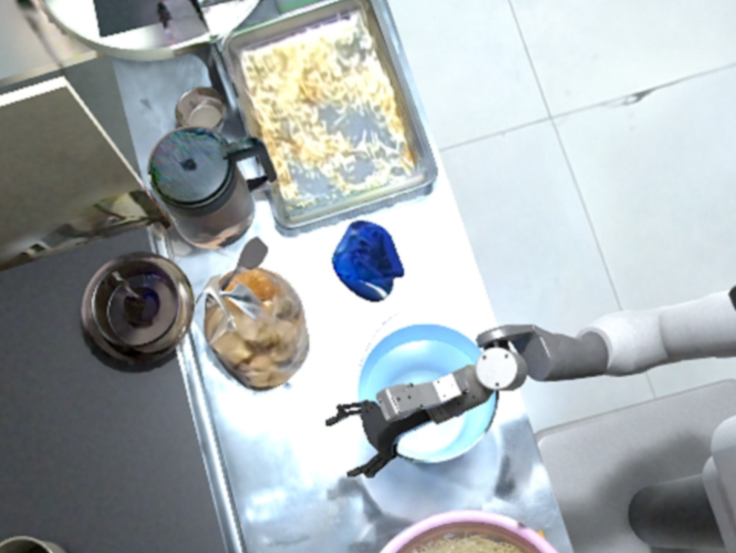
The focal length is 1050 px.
Which is nearer to us in this shot, the spot at (221, 20) or the jug at (185, 157)?
the jug at (185, 157)
If you stretched a string from the metal tray at (317, 80) straight to the jug at (185, 157), how long would it be? Roughly is fine. Spell it out.
thirty-eight centimetres
Give me the depth of the spot at (48, 490). Roughly is fine. Spell it out.
one hundred seventy-five centimetres
I'd like to know the distance between the spot at (338, 414) and the spot at (652, 475). Roughly is fine. Spell it out.
one hundred three centimetres
Depth estimate for the metal tray at (317, 80), please. Roughly is fine. Spell it out.
one hundred ninety-five centimetres
depth of the spot at (338, 414)
Roughly is fine. Spell it out.
one hundred fifty-two centimetres
Can you tell how far the spot at (686, 454) is from the camera? Roughly is fine. Spell it out.
two hundred thirty centimetres
Depth-wise, which is further back, the spot at (176, 157) or the spot at (652, 475)?
the spot at (652, 475)
